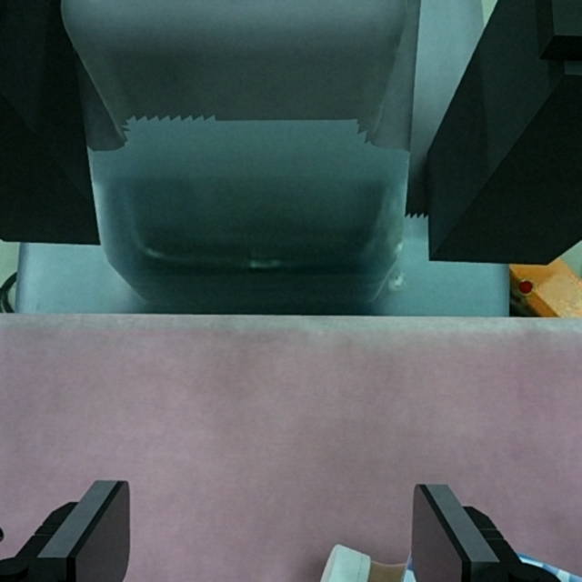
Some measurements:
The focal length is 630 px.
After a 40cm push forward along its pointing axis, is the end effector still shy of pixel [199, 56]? no
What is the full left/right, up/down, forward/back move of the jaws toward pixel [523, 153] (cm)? 18.7cm to the right, 12.6cm up, 34.5cm forward
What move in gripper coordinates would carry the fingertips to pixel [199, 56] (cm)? 4.6cm to the left, 17.2cm up, 25.5cm forward
